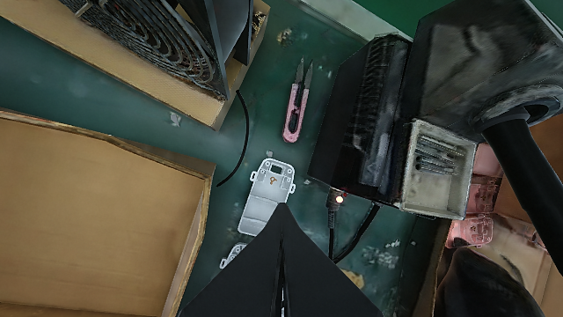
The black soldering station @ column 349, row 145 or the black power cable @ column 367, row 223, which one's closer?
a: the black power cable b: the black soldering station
b
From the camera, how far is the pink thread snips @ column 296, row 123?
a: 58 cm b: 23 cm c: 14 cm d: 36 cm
b
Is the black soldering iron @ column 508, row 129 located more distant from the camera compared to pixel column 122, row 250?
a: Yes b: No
b
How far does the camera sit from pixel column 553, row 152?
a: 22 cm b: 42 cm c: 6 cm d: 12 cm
a
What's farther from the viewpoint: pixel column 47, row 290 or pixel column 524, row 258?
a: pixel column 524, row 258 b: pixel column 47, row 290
a
